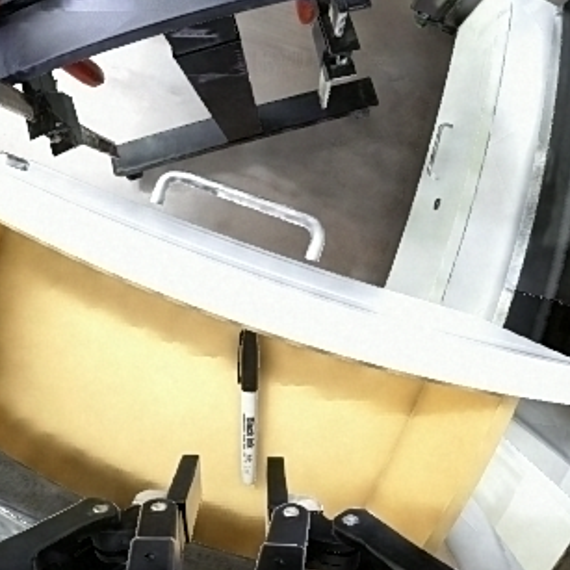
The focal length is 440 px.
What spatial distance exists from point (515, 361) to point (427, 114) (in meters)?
0.921

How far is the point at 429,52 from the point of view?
0.932m

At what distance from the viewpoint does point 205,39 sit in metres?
0.380

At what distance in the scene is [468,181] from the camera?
612 millimetres

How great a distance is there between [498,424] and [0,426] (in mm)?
391

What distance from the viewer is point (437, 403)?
0.295 metres

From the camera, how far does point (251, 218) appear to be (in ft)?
3.228

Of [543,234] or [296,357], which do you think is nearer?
[296,357]

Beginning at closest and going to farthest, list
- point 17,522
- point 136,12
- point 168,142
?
1. point 17,522
2. point 136,12
3. point 168,142

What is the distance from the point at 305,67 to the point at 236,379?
0.847 meters

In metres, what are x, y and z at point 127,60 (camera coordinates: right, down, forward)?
(-0.397, -0.542, 0.923)

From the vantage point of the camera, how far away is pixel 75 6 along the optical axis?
19.1 centimetres

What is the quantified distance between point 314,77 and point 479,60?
1.384 feet

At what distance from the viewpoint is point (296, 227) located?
0.988 metres

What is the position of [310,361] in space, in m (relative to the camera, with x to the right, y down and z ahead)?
(0.019, 0.057, 0.323)

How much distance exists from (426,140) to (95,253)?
953 mm

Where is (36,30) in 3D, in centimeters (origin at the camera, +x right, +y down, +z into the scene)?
(-14.8, -14.0, 19.2)

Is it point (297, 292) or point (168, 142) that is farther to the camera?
point (168, 142)

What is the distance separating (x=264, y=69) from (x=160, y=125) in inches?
11.22

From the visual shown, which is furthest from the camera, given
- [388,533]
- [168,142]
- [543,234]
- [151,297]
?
[168,142]

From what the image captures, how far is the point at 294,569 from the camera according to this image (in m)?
0.099

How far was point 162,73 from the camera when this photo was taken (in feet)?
3.051
